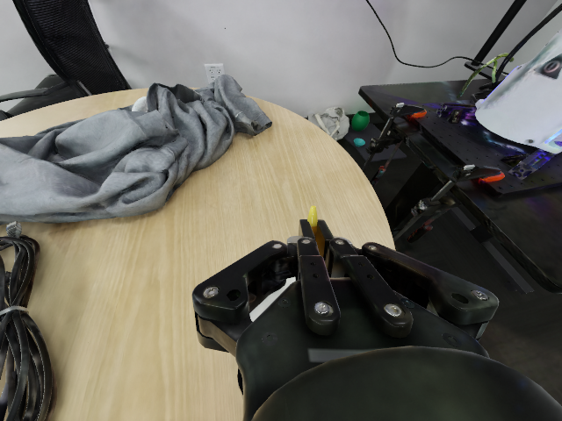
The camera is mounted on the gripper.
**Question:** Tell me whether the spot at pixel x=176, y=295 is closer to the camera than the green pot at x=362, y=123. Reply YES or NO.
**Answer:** YES

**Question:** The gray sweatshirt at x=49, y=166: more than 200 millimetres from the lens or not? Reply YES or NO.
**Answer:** YES

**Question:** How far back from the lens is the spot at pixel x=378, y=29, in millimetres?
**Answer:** 1338 millimetres

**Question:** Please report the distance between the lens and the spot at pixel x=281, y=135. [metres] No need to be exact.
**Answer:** 0.50 metres

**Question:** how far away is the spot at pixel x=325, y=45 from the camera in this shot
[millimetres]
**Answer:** 1343 millimetres

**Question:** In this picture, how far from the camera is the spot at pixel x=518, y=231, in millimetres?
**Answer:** 312 millimetres

